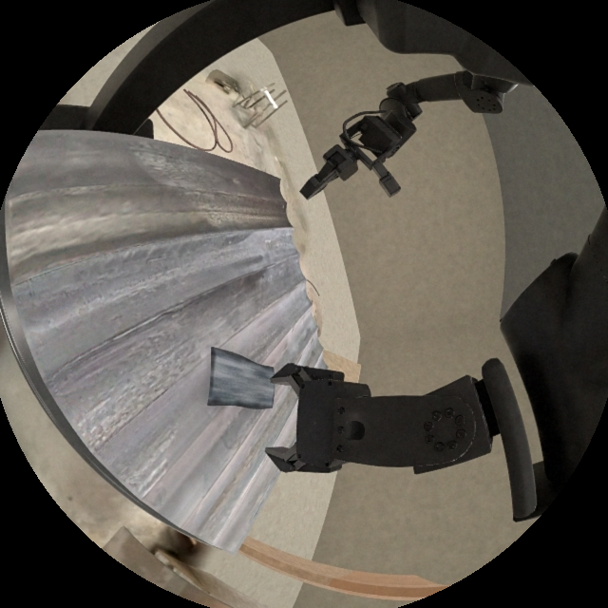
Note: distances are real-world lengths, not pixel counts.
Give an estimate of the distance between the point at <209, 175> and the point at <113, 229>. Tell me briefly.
roughly 163 mm
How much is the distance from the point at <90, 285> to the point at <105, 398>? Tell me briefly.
Somewhere around 85 mm.
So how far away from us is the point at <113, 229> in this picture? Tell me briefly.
Roughly 126 mm.
